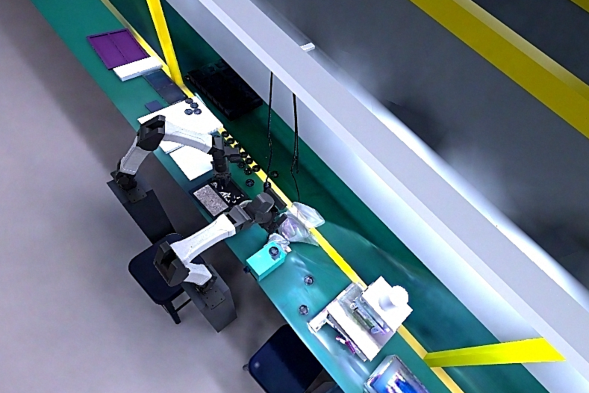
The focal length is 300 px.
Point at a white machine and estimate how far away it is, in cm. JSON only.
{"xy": [361, 317], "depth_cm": 121.4}
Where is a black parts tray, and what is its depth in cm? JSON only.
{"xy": [234, 188], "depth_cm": 152.7}
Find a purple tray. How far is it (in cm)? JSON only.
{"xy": [119, 45], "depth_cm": 180.5}
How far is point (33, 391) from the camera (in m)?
1.57
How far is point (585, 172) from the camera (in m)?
0.54
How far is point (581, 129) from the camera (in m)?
0.48
